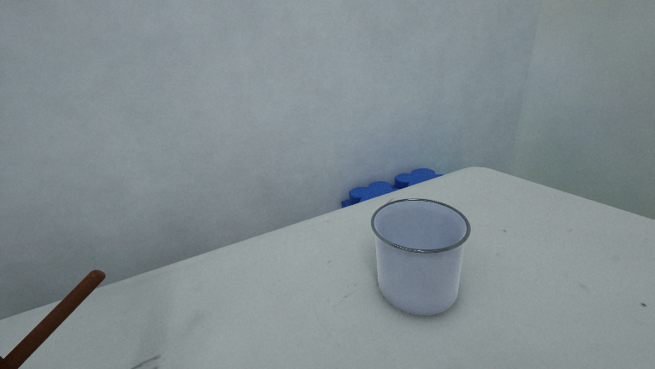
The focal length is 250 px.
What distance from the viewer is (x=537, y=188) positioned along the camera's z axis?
20.07 inches

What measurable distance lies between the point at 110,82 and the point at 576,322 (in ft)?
2.476

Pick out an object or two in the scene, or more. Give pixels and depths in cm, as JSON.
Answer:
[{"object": "white mug", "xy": [429, 287], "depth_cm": 26.9}, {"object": "brown wooden mug tree", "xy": [28, 348], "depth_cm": 13.9}]

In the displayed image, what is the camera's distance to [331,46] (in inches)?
22.68

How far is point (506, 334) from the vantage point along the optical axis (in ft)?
0.859

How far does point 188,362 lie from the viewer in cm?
27.7

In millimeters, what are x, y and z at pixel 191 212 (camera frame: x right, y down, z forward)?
(-317, 65, 585)

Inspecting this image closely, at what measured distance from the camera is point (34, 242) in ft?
1.614

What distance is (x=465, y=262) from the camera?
35.7cm

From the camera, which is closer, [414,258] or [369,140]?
[414,258]

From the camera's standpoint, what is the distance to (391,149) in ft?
2.432

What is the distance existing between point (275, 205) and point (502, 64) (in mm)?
823

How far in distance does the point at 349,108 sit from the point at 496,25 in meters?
0.518

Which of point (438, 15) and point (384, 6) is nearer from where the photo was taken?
point (384, 6)

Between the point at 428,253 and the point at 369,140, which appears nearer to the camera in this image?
the point at 428,253

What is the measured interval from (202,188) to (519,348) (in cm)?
59.9

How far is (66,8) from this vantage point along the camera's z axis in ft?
1.321

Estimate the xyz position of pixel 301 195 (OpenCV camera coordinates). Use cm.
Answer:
(-7.0, 2.9, 67.9)
